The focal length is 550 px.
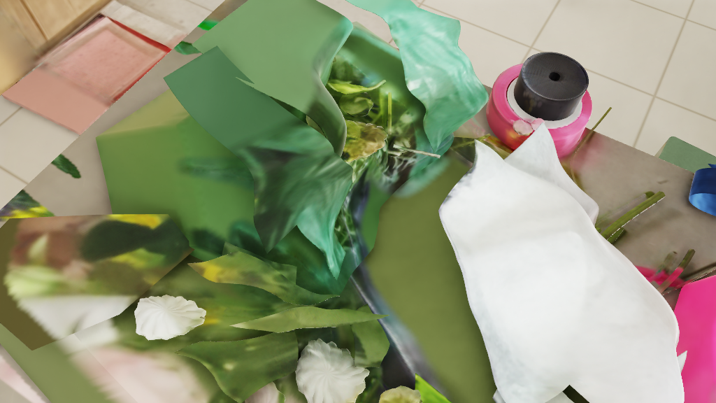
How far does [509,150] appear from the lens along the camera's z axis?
440 mm

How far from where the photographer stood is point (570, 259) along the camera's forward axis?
28.3cm

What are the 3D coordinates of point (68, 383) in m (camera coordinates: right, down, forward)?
(-0.170, 0.107, 0.320)

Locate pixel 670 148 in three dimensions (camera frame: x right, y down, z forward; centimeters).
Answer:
(66.3, -11.2, 116.3)

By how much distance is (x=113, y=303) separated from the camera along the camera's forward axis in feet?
1.004

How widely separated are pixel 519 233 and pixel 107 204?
0.977ft

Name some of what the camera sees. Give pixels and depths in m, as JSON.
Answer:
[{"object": "black cylinder", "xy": [562, 89], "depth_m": 0.412}]

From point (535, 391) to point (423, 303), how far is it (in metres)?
0.081

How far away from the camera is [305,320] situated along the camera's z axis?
0.907 feet

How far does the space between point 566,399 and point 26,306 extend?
0.958 ft

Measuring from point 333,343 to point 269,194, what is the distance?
92mm

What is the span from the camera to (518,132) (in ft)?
1.355

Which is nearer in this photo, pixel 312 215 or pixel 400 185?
pixel 312 215

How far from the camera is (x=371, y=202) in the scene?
379mm

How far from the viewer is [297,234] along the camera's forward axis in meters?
0.324

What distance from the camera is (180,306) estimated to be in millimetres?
297

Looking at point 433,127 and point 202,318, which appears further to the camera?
point 433,127

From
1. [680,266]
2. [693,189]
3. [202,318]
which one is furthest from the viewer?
[693,189]
